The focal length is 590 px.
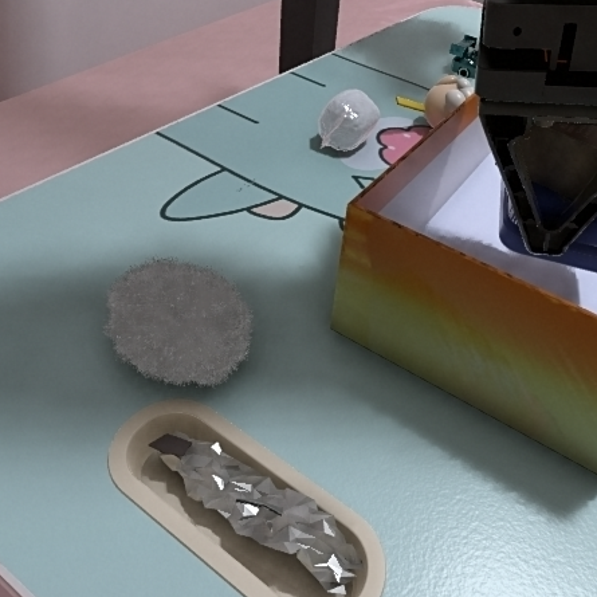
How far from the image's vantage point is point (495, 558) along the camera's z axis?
0.633ft

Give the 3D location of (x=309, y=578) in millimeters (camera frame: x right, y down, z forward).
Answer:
(5, 92, 202)

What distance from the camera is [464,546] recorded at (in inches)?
7.69

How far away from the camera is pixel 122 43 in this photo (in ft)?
2.946

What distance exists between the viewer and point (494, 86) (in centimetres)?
16.8

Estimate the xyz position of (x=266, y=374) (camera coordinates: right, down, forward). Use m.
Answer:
(-0.011, 0.030, 0.241)

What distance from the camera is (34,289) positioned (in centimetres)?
26.8

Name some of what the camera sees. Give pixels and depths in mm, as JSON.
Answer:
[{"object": "grey pom pom", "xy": [189, 338], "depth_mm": 211}]

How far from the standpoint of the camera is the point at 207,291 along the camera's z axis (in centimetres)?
21.8

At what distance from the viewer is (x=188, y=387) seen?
0.235 m

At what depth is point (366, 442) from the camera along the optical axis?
0.221 meters
